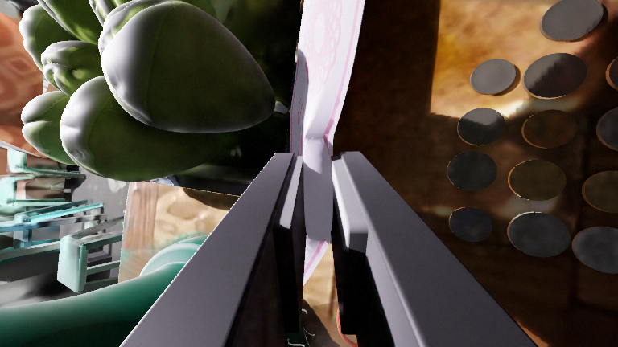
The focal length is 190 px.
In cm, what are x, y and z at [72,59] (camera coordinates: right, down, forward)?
(-17.1, -8.3, 14.0)

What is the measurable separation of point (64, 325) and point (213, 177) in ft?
0.361

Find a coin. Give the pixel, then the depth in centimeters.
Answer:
(566, 70), 11.4 centimeters

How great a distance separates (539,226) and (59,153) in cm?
37.6

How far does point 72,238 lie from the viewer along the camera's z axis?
4.096ft

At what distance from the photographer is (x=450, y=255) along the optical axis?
0.072 ft

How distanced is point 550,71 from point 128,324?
0.298 m

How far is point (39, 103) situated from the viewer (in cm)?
16.6

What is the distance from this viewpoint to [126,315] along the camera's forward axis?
0.124 m

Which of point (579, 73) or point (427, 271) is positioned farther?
point (579, 73)

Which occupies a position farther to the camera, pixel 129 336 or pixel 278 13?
pixel 278 13

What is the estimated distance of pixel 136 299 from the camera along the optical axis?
139 millimetres

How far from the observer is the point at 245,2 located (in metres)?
0.212

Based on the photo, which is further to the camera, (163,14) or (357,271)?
(163,14)

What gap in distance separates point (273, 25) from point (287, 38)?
25 millimetres

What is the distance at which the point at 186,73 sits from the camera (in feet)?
0.278

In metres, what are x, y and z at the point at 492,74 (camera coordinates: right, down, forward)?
(0.120, -0.065, 0.127)

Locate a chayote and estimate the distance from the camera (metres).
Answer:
(177, 75), 0.084 metres

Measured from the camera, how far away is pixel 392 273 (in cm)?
2.0
